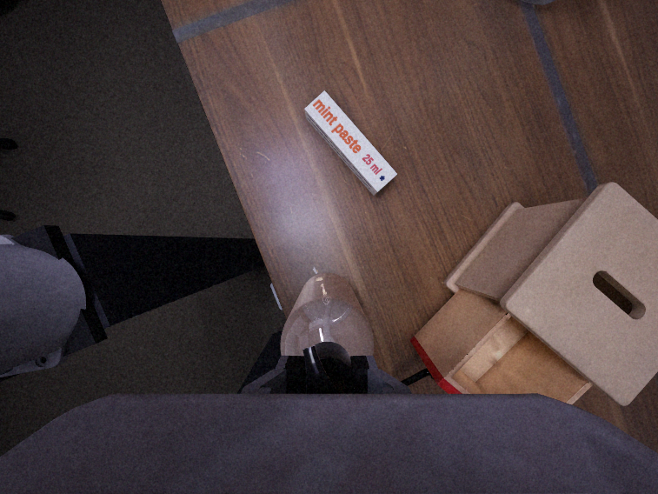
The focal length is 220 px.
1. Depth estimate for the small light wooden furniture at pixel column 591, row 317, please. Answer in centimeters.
roughly 19.7 cm
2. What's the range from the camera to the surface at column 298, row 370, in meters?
roughly 0.124 m
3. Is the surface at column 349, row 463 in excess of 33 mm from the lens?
yep
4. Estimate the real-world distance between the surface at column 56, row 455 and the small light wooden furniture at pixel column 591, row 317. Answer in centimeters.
roughly 34.6 cm
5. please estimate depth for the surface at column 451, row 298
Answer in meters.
roughly 0.297 m
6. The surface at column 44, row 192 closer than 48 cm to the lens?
nope
